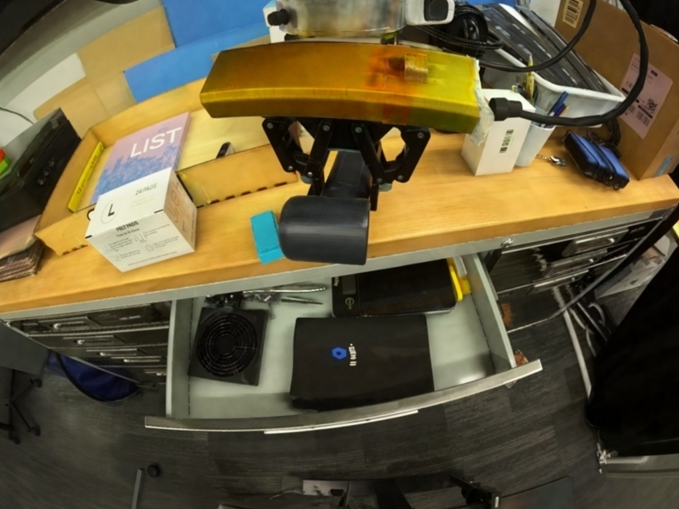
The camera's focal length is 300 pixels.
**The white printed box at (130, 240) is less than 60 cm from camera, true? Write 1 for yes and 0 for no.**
1

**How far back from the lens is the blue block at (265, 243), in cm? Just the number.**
35.1

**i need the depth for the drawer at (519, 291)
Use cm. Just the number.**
61.6

